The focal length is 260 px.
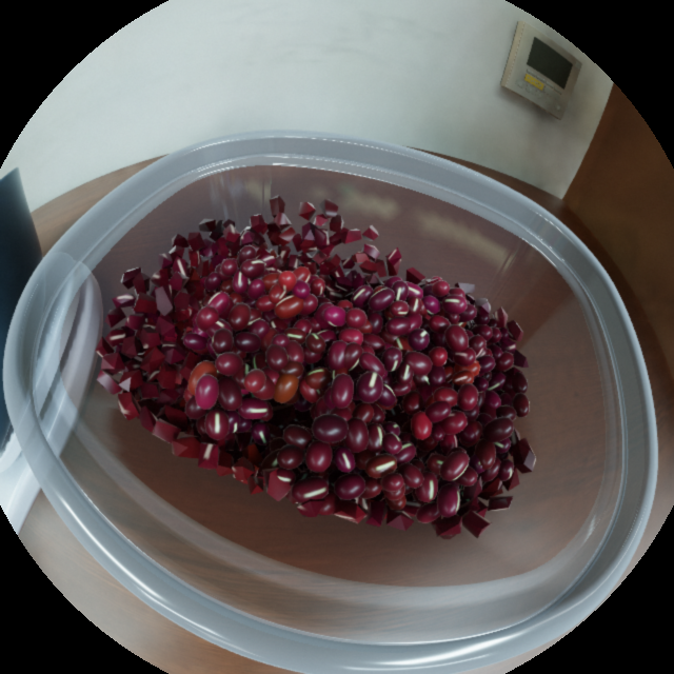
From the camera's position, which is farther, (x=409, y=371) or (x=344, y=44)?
(x=344, y=44)

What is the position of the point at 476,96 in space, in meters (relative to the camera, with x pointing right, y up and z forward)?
(0.189, 0.326, 0.205)

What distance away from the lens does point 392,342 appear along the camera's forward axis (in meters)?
0.081

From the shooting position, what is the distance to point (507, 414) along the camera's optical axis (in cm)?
6.6

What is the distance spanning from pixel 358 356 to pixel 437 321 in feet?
0.091

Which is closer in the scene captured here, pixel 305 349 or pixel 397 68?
pixel 305 349

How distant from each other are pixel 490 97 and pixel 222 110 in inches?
14.26

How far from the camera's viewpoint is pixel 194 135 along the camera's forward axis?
0.245 metres

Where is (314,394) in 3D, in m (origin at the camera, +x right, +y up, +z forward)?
(-0.006, -0.015, 0.068)

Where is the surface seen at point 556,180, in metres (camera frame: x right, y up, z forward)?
(0.403, 0.287, 0.291)

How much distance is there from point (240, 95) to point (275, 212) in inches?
11.93

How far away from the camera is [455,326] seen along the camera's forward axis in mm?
70

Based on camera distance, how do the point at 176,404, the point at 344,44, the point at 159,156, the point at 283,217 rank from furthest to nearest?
the point at 159,156 → the point at 344,44 → the point at 283,217 → the point at 176,404

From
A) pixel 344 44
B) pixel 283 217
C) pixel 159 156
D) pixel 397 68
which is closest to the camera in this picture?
pixel 283 217

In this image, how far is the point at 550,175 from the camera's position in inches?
11.26

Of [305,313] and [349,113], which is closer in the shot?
[305,313]

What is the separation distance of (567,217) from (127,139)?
27.17 inches

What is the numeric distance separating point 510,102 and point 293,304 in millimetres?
432

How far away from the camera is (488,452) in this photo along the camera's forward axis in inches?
2.23

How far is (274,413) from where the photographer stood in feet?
0.240

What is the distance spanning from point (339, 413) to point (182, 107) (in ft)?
1.342

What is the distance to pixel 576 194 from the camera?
28.1 cm

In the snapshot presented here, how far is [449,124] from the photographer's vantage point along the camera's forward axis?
9.94 inches
